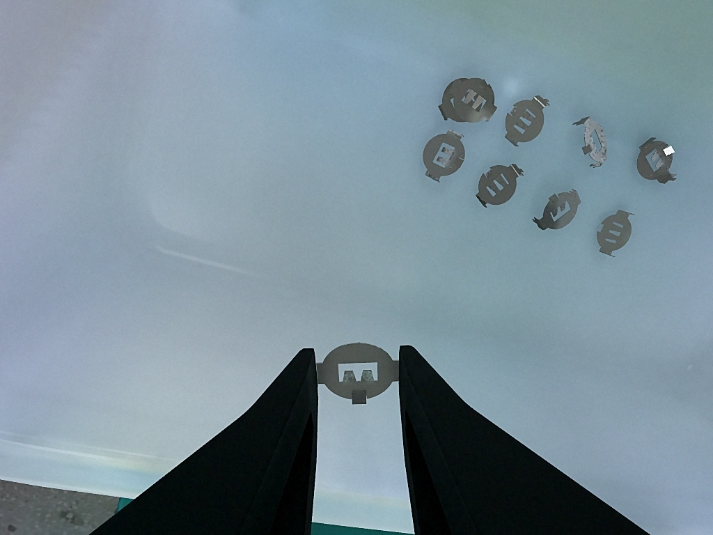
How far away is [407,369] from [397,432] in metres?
0.08

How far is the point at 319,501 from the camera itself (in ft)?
0.48

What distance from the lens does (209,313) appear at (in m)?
0.19

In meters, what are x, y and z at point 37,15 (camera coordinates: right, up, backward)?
(-0.089, 0.070, -0.137)

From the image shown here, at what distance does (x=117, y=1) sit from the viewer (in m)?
0.17

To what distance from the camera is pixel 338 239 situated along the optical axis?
22.0 centimetres

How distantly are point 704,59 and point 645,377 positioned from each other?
15.6cm

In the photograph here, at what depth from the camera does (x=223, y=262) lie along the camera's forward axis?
21.5 cm

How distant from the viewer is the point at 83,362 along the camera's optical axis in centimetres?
15.2

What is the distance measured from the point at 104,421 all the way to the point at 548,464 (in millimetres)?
125

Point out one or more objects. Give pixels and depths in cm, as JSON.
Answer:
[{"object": "metal disc", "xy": [358, 390], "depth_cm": 12.0}]

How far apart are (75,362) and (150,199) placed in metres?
0.08

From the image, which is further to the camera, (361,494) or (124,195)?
(124,195)

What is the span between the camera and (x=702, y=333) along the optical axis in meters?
0.26

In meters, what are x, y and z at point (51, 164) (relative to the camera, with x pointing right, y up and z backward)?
(-0.100, 0.034, -0.159)

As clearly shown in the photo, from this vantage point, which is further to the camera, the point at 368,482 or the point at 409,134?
the point at 409,134

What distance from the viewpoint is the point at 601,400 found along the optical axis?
0.23 meters

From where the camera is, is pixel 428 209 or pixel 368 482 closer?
pixel 368 482
